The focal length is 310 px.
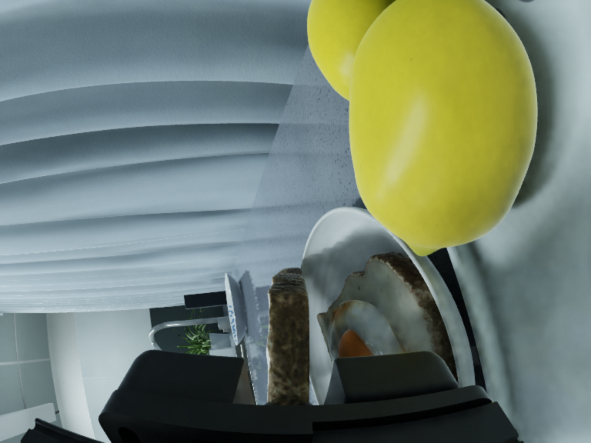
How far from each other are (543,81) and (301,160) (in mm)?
261

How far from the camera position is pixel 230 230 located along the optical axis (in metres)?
0.75

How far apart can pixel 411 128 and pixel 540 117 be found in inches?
2.28

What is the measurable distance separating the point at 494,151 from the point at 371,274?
11.2 cm

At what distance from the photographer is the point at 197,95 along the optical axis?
0.34 meters

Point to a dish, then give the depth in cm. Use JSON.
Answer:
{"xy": [240, 322], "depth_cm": 88.1}

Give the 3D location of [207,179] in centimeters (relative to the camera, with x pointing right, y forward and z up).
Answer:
(-15.0, 50.7, 7.2)

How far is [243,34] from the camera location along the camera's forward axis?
276mm

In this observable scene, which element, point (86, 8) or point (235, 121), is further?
point (235, 121)

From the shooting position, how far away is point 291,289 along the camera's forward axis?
0.474 feet

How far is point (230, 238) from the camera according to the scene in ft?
2.65

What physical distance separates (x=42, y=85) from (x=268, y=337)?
33.6 centimetres

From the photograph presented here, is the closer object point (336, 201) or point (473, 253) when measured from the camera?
point (473, 253)

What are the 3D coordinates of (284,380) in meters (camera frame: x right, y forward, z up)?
(-0.005, 0.115, -0.065)

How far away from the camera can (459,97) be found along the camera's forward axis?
0.190 ft

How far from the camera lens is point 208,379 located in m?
0.04

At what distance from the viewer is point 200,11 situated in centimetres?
24.4

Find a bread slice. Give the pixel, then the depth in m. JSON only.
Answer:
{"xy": [279, 349], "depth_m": 0.120}

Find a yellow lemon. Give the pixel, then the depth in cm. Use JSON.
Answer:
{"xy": [469, 134], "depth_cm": 6.0}
